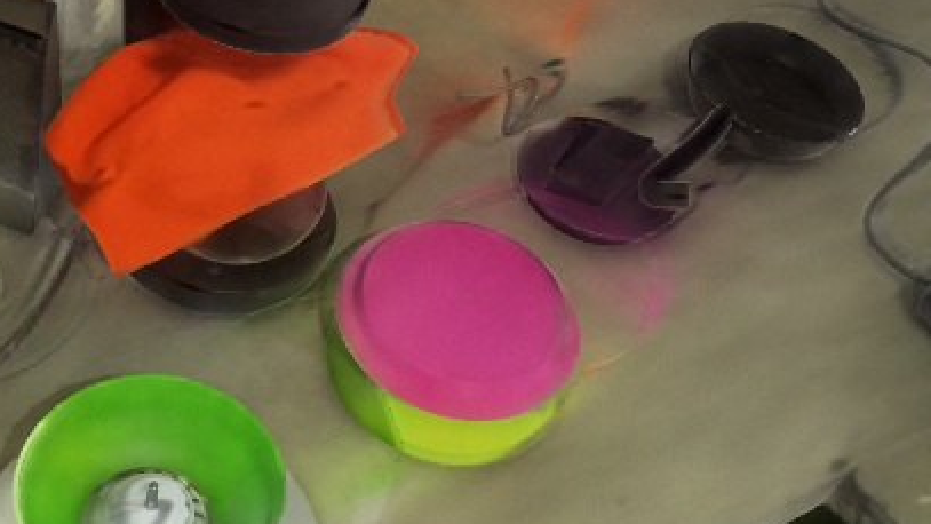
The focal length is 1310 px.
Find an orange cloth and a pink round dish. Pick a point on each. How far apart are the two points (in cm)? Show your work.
Orange cloth: pixel (236, 145), depth ≈ 86.5 cm
Pink round dish: pixel (431, 303), depth ≈ 91.5 cm
Difference across the image ≈ 16.9 cm
Depth difference = 91.5 - 86.5 = 5.0 cm
Distance = √(difference across the image² + depth difference²) = √(16.9² + 5.0²) = 17.6 cm
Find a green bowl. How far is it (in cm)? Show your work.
Location: (120, 440)
Edges: (14, 498), (285, 498)
Size in pixels = 285 - 14 = 271 px
Physical size ≈ 15.9 cm
Depth = focal length · physical size / size in pixels = 1310 · 15.9 / 271 = 76.9 cm
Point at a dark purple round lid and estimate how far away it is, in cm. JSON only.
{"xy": [566, 193], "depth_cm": 107.1}
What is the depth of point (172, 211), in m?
0.860
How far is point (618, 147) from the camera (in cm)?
108.9
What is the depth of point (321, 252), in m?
0.982
